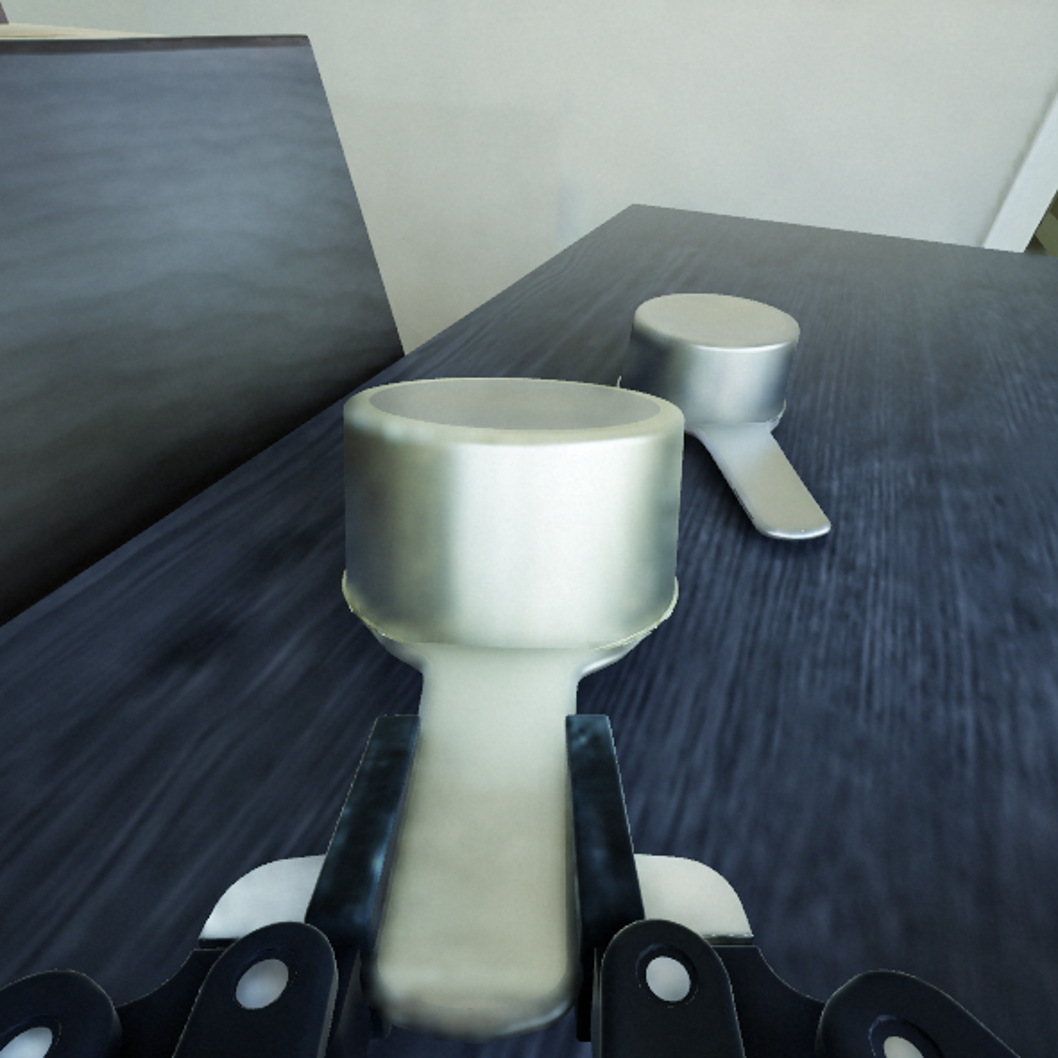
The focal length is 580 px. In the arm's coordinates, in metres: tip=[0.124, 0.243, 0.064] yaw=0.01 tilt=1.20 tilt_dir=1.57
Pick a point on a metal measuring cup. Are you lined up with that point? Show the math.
Metal measuring cup: at (699, 335)
Where the gripper would land if it went straight down: (497, 831)
Gap right in the image ~ 0.071 m
Gap up in the image ~ 0.172 m
Image right, in the arm's axes = (cos(yaw), sin(yaw)) = (cos(0.01), sin(0.01)) = (1.000, 0.010)
Image up, in the arm's axes = (-sin(yaw), cos(yaw)) = (-0.010, 1.000)
Move = gap right * image right + gap up * image up = 0.071 * (1.000, 0.010) + 0.172 * (-0.010, 1.000) = (0.069, 0.173) m
Goal = tip + move = (0.124, 0.243) + (0.069, 0.173) = (0.193, 0.416) m
Distance to move = sqrt(0.069**2 + 0.173**2) = 0.186 m
Lined up (within 0.02 m)? 0.186 >= 0.02, so no
